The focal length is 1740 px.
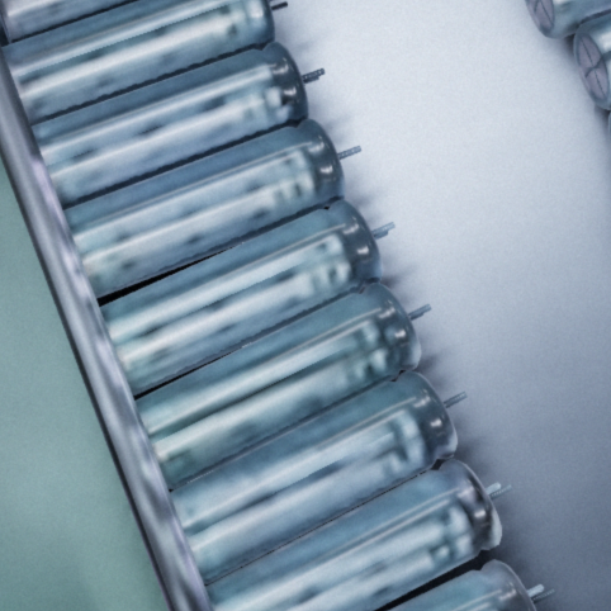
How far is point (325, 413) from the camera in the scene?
9.55 inches

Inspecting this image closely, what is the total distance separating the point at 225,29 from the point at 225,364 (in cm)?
5.1

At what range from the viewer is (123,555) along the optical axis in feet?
0.811

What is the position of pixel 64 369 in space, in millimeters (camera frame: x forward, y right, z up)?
(256, -36, -9)

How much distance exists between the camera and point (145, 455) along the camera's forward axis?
233 millimetres

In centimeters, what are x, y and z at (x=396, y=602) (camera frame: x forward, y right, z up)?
(24.5, 1.3, -4.2)

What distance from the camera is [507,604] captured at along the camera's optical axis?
231 millimetres

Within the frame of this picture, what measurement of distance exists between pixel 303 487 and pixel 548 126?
0.238 ft

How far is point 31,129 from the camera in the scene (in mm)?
248

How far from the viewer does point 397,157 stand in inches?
10.52

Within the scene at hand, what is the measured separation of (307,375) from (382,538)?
0.081 feet

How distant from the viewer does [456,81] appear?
272 millimetres

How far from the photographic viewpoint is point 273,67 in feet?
0.837

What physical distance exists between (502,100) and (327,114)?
0.027m
